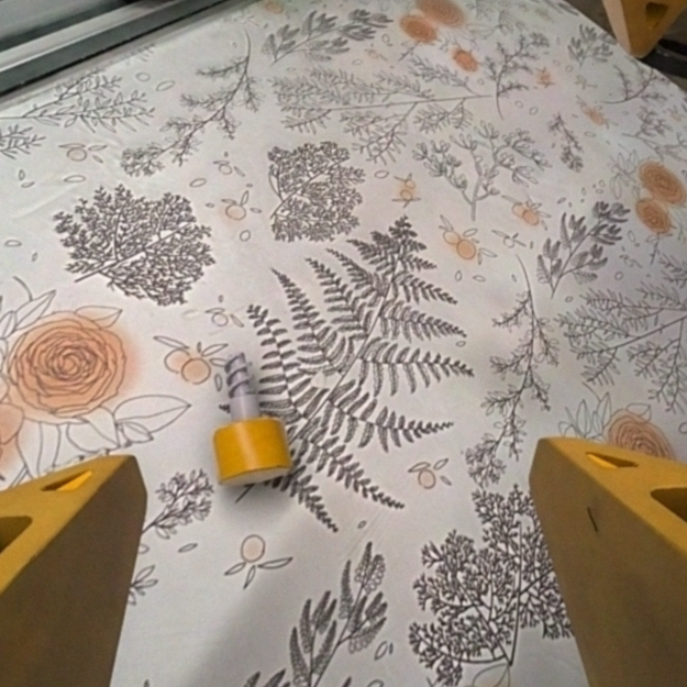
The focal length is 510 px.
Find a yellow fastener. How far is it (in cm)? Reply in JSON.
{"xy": [237, 454], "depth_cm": 16.4}
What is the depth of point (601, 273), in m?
0.295
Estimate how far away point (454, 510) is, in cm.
20.2
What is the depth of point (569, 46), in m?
0.412
